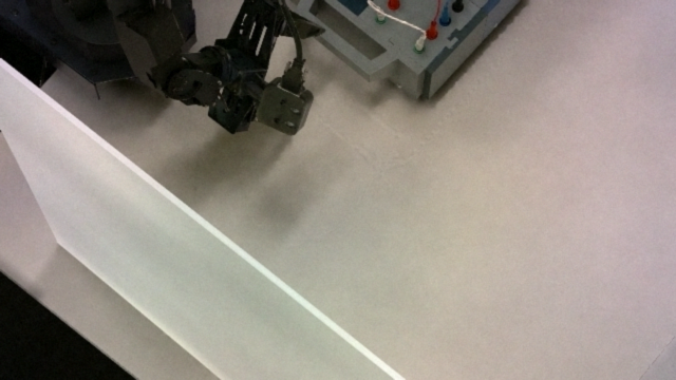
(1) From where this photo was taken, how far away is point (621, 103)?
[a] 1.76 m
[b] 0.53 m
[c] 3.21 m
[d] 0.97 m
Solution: [a]
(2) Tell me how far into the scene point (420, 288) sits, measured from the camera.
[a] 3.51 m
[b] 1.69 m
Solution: [b]
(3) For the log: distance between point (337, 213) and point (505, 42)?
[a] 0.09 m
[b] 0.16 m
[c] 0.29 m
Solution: [c]
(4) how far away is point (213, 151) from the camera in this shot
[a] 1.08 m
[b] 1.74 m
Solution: [b]
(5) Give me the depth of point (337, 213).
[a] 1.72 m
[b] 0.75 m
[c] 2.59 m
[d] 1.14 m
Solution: [a]
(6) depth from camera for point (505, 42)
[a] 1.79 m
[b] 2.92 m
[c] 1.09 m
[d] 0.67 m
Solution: [a]
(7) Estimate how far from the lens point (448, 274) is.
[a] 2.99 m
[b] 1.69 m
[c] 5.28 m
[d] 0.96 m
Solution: [b]
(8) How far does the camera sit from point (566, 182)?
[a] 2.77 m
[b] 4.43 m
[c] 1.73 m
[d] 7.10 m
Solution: [c]
